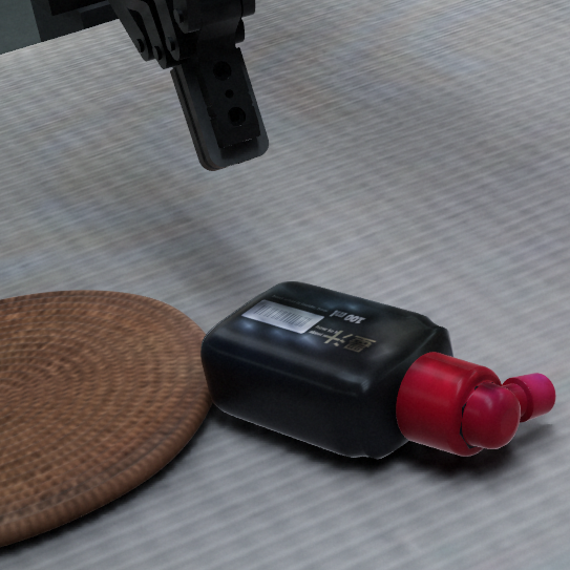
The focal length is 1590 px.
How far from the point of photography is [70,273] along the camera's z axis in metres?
0.644

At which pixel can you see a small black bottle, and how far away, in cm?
(329, 395), 47.2 cm

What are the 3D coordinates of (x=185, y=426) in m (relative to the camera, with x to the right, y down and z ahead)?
(-0.032, 0.045, 0.508)

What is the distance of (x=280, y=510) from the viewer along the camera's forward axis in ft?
1.551

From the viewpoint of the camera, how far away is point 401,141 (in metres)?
0.705

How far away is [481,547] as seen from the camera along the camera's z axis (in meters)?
0.440

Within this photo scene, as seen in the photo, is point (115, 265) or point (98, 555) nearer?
point (98, 555)

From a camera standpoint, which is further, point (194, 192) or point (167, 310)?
point (194, 192)

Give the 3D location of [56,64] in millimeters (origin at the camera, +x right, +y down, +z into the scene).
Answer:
(-127, -122, 887)

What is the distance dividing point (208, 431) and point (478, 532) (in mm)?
109

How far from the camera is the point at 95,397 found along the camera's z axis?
0.534 m

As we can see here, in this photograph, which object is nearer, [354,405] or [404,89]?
[354,405]

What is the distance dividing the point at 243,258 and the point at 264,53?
24.2 centimetres

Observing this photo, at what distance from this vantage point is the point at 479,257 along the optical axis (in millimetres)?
593

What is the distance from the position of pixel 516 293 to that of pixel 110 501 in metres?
0.168

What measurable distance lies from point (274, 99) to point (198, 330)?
9.52 inches

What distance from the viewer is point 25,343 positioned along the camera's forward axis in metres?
0.577

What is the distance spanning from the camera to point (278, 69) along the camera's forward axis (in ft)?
2.675
